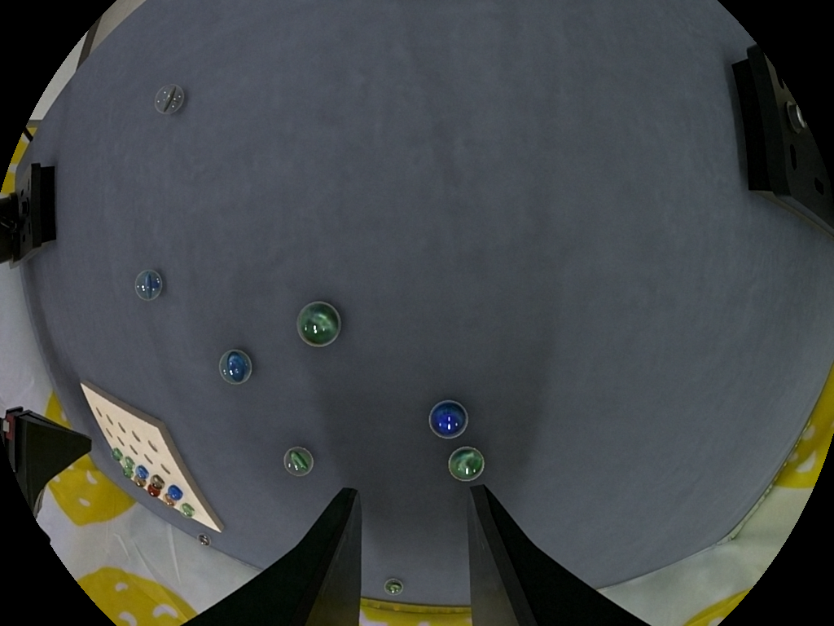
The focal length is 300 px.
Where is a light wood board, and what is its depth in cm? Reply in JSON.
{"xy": [144, 448], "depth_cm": 14.6}
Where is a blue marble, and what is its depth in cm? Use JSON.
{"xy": [230, 369], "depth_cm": 9.7}
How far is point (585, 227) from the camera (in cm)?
8.2
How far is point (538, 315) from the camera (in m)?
0.09
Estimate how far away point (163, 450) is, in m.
0.14
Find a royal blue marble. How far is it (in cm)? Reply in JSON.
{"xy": [447, 423], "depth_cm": 9.4}
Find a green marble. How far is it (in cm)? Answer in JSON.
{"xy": [462, 460], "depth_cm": 10.2}
